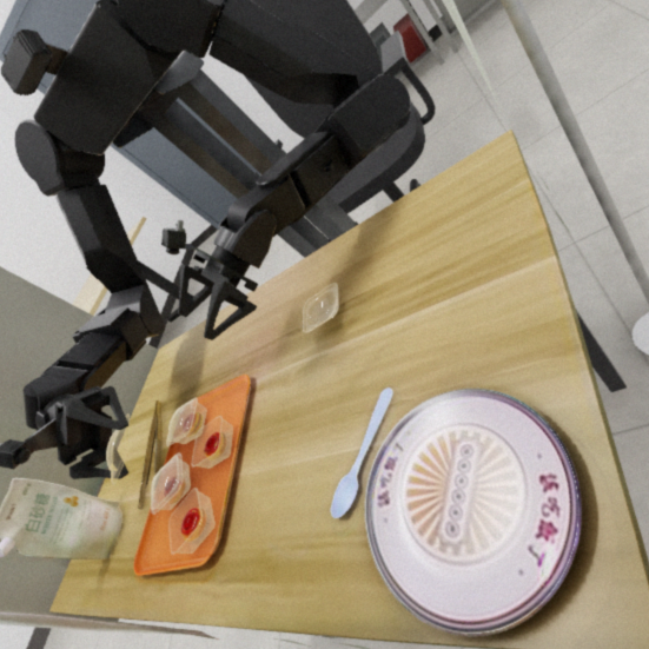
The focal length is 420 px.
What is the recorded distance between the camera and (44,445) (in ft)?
1.938

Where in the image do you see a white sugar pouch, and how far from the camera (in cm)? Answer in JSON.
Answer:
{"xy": [98, 524], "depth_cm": 76.1}

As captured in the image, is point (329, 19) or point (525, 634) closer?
point (525, 634)

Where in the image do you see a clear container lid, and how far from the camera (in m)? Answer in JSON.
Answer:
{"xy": [316, 315], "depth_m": 0.696}

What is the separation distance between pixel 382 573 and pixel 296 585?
125mm

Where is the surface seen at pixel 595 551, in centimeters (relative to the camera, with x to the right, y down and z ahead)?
(18.9, 15.8, 29.8)

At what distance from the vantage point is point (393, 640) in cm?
36.1

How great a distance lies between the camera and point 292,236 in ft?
3.435

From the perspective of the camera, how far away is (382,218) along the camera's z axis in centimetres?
72.0

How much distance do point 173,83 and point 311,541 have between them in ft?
2.474

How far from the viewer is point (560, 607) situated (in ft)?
0.974

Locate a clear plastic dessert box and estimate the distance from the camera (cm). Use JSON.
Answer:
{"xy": [177, 516], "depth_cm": 63.4}

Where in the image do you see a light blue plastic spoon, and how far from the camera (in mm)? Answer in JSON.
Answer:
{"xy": [343, 488], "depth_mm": 474}

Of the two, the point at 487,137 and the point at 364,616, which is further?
the point at 487,137

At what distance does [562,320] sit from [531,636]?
0.256 m

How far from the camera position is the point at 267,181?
0.601 m

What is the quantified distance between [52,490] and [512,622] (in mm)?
784

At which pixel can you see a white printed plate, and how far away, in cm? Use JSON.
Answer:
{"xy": [457, 535], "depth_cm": 36.4}

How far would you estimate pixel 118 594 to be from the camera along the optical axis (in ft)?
2.232

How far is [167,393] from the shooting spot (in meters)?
0.964

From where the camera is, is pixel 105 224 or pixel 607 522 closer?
pixel 607 522

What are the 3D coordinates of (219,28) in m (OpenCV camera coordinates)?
(-0.153, -0.434, 0.598)
